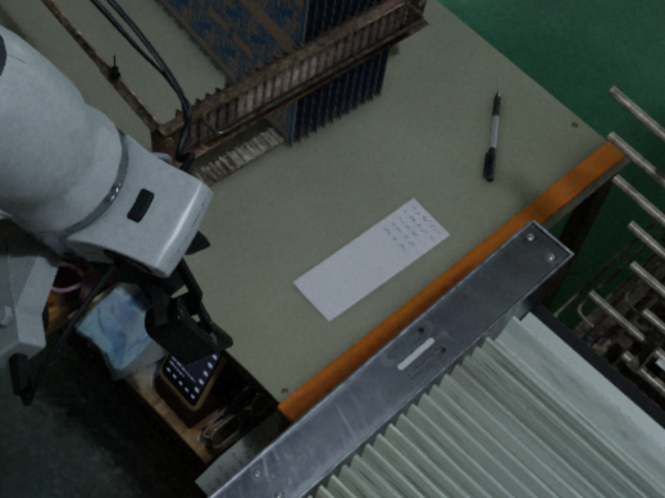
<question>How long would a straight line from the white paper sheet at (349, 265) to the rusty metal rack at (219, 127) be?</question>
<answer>0.8 feet</answer>
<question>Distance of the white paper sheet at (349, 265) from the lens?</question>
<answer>5.7 feet</answer>
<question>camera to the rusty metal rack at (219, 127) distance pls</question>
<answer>5.4 feet</answer>
